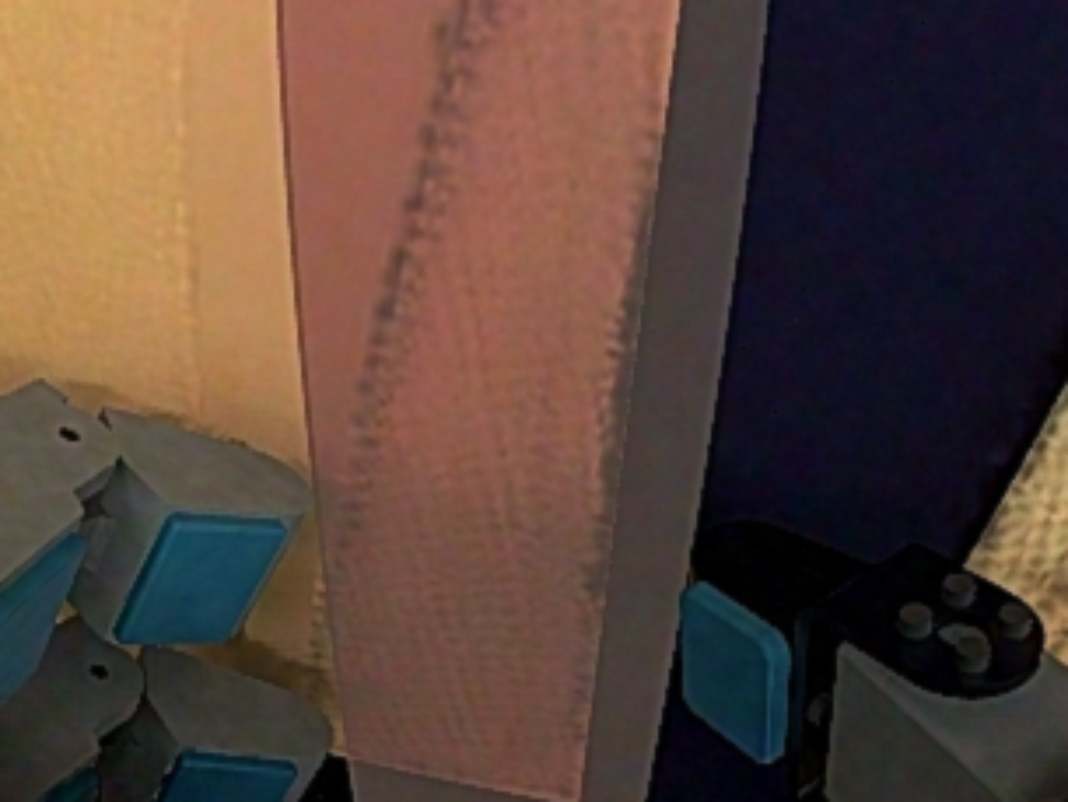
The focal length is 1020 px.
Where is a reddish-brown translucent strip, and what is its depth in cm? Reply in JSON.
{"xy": [502, 183], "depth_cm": 11.1}
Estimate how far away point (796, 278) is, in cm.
13.1
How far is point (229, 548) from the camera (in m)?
0.128
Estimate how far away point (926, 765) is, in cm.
10.1
